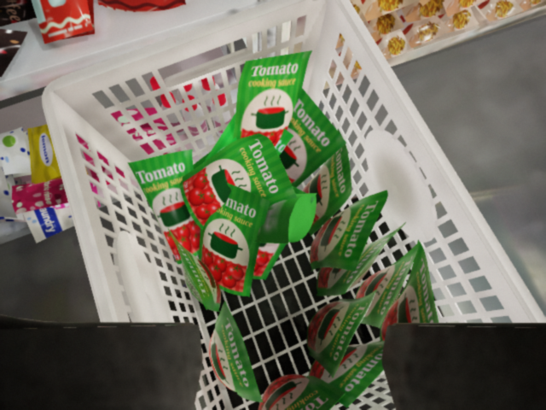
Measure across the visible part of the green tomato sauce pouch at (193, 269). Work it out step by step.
Physical size ~ 3.3 cm
Endpoints: (184, 276), (204, 263)
Size in pixels = sqrt((204 - 184)**2 + (276 - 263)**2) = 24 px
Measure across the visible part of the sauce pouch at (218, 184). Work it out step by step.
Physical size ~ 16.1 cm
Endpoints: (182, 197), (282, 163)
Size in pixels = sqrt((282 - 182)**2 + (197 - 163)**2) = 106 px
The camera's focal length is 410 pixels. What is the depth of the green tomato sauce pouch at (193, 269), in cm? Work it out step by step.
Distance from the camera = focal length * physical size / size in pixels = 410 * 3.3 / 24 = 56.4 cm
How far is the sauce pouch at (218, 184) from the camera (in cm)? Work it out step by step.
Distance from the camera = focal length * physical size / size in pixels = 410 * 16.1 / 106 = 62.3 cm
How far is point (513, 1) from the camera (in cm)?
118.9
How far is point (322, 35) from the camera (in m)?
0.530
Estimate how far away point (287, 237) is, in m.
0.548
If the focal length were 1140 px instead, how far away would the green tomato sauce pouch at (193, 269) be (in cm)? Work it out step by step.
Distance from the camera = focal length * physical size / size in pixels = 1140 * 3.3 / 24 = 156.8 cm
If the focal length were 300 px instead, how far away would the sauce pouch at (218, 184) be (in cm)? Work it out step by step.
Distance from the camera = focal length * physical size / size in pixels = 300 * 16.1 / 106 = 45.6 cm
